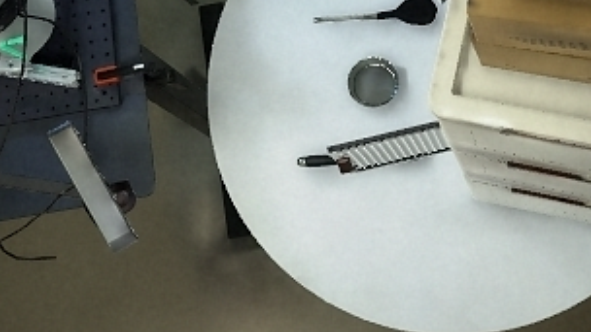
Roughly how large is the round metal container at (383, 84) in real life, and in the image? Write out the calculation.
Real size ≈ 9.2 cm
Edge pixels: (373, 56), (373, 106)
Size in pixels = 106 − 56 = 50 px
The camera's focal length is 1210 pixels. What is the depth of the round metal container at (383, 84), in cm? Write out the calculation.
Depth = focal length × real size ÷ size in pixels = 1210 × 9.2 ÷ 50 = 222.6 cm
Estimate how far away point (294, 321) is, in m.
2.89
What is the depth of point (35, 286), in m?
2.99
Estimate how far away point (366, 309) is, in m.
2.15
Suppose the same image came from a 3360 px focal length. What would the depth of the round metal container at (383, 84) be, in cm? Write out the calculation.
Depth = focal length × real size ÷ size in pixels = 3360 × 9.2 ÷ 50 = 618.2 cm
